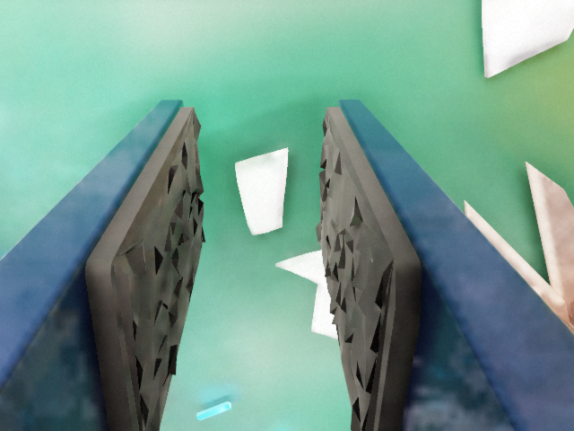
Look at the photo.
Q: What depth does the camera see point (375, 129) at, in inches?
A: 2.7
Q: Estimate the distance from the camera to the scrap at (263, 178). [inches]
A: 3.9
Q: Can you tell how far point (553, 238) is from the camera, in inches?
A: 4.1
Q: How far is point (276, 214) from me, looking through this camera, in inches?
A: 4.0
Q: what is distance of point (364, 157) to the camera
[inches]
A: 2.4
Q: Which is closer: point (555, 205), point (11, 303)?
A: point (11, 303)
